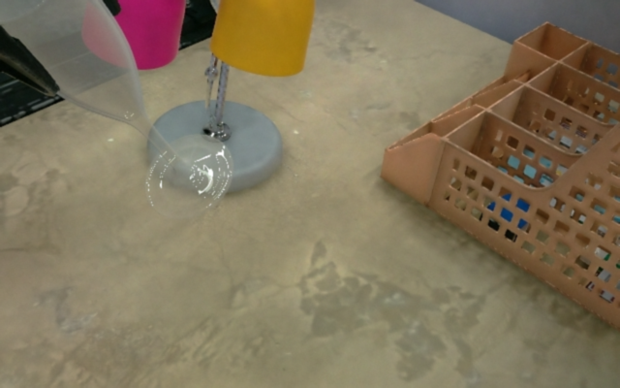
How long would a straight line from point (442, 362) to the light brown file organizer near (529, 87) be? Reply in plain English.
Around 35.0 centimetres, point to point.
the depth at the light brown file organizer near (529, 87)? Reply in plain English.
81.7 centimetres, roughly.
Distance, point (380, 216) to point (283, 90)? Reply in plain English.
approx 24.8 centimetres
What's the range from the camera to point (283, 90)? Reply in plain English.
It's about 92.4 centimetres away.
Could you estimate how far point (248, 307) is from the camera? Reply in plain English.
The depth is 65.3 centimetres.
How much distance separates the camera from point (380, 216)? Reply in plain English.
76.3 centimetres.
How much extra depth does point (73, 147) have over point (442, 362)? Reply in plain English.
Point (73, 147) is 16.6 centimetres farther back.
